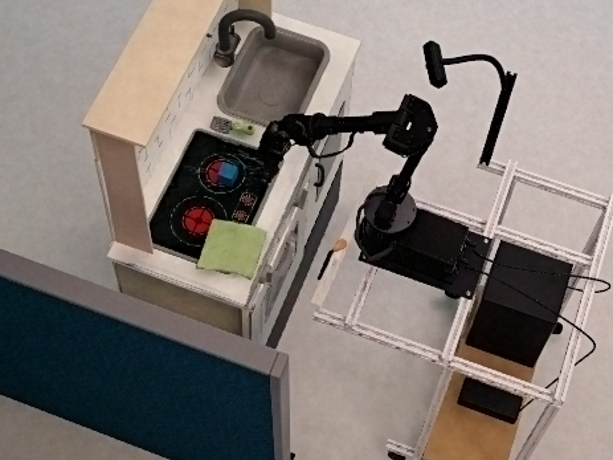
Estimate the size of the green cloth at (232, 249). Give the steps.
True span ≈ 10.7 cm
Opposite edges: (205, 241), (259, 257)
Span in pixels = √((259 - 205)² + (257 - 241)²) = 56 px
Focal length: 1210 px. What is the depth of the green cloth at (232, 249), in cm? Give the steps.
Distance from the camera = focal length · true span / span in pixels = 1210 · 10.7 / 56 = 231.2 cm
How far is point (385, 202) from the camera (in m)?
2.216
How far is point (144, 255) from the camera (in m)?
2.281
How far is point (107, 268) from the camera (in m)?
3.008
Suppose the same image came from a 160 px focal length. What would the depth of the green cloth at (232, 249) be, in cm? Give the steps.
Distance from the camera = focal length · true span / span in pixels = 160 · 10.7 / 56 = 30.6 cm
